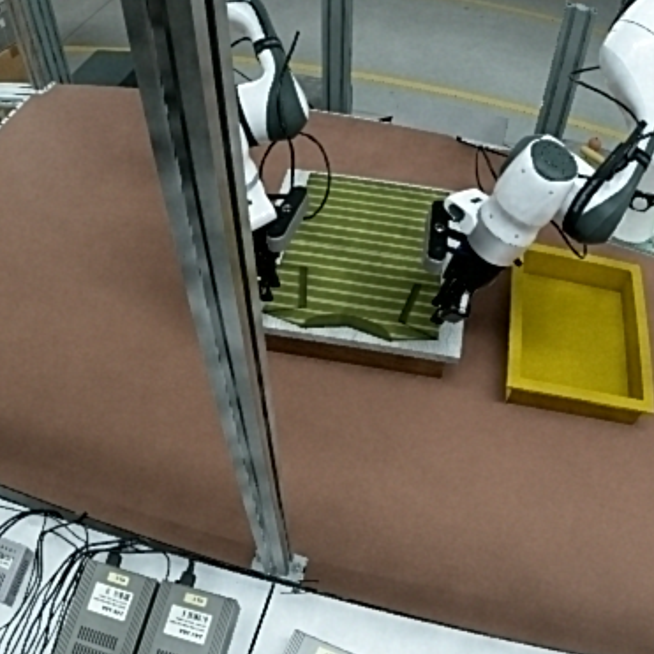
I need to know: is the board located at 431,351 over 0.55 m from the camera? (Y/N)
Y.
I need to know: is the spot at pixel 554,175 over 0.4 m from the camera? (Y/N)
Y.
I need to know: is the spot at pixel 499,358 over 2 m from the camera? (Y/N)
N.
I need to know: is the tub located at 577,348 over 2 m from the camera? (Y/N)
N.
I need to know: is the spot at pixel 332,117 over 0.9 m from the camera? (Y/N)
Y.
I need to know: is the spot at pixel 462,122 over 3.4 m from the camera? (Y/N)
N.
